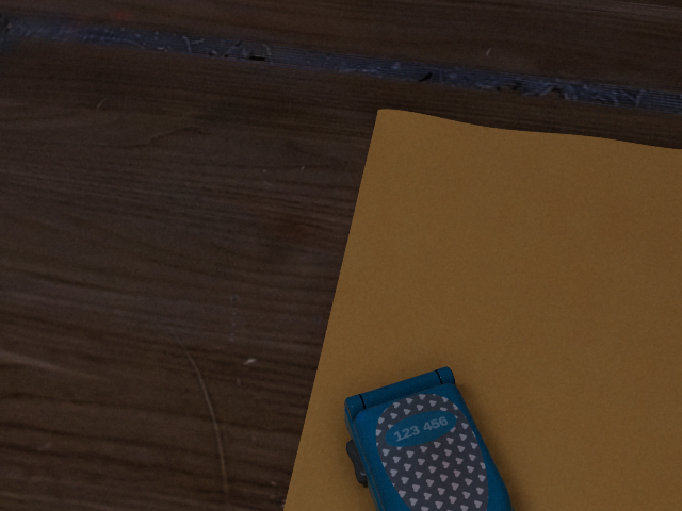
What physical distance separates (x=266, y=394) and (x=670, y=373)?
19.2 centimetres

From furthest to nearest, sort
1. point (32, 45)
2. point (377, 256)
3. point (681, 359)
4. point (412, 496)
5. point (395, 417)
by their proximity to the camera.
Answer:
point (32, 45) > point (377, 256) > point (681, 359) > point (395, 417) > point (412, 496)

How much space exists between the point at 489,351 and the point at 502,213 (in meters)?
0.09

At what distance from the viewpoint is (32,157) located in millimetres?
474

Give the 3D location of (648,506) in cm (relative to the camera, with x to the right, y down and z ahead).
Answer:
(13.1, 10.7, 33.7)

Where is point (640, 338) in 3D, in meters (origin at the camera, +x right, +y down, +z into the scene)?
(0.147, 0.040, 0.386)

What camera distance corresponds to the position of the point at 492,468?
0.32 m

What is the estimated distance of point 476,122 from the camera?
1.584 feet

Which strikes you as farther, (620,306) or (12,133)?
(12,133)

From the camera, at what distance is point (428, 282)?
0.41 meters

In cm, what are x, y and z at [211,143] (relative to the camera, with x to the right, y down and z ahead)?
(-7.8, -6.8, 47.7)

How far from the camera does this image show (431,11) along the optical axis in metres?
0.55

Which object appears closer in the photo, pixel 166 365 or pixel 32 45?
pixel 166 365

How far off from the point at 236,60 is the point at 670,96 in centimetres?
27.9

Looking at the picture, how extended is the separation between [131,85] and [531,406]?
0.32 m

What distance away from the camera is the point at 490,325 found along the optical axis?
0.39 meters

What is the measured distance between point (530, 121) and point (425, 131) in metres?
0.07

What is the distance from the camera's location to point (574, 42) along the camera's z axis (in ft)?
1.73

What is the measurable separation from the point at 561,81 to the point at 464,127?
7.9 centimetres

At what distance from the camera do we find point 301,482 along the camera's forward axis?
1.133 ft

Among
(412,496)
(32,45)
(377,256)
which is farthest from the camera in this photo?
(32,45)

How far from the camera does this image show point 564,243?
0.42m

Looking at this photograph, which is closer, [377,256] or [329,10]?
[377,256]
